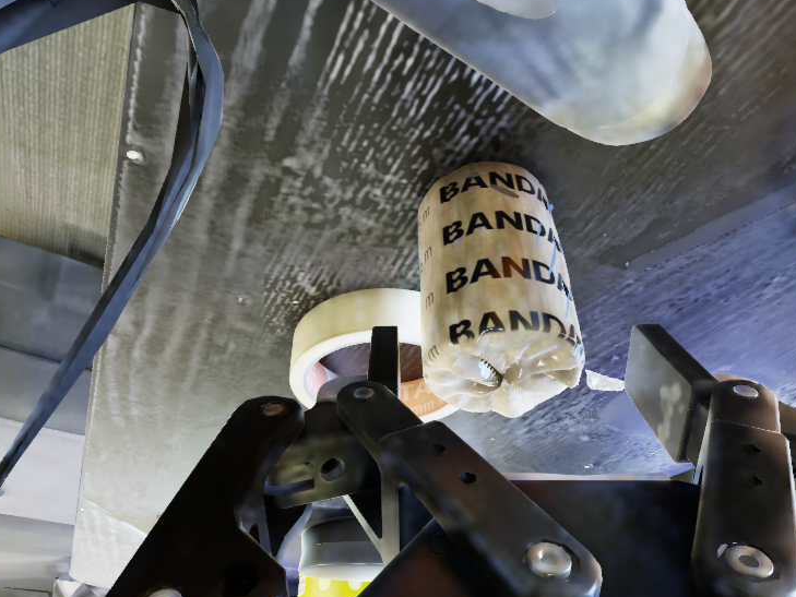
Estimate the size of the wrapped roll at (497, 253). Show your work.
Real span ≈ 8.8 cm
Edge pixels: (493, 161), (506, 416)
Span in pixels = √((506 - 493)² + (416 - 161)²) = 255 px
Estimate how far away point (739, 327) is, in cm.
28.6
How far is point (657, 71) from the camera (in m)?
0.113
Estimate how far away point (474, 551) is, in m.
0.077
